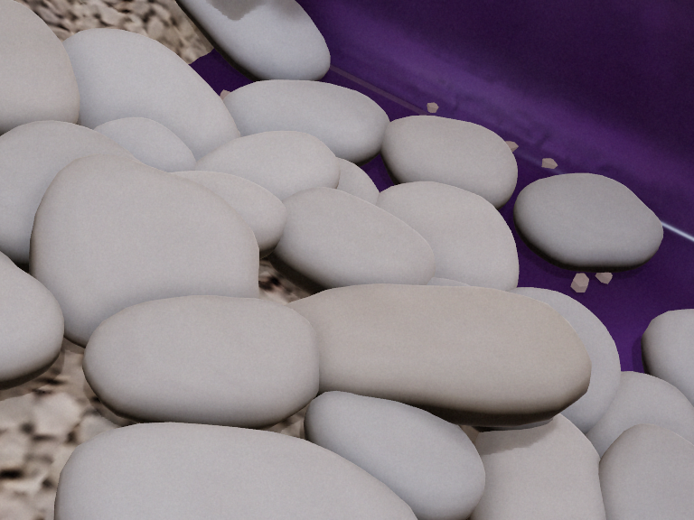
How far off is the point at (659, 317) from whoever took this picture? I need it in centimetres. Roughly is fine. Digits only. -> 20
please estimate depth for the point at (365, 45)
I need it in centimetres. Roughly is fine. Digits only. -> 25
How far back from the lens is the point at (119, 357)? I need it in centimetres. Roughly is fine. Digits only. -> 13
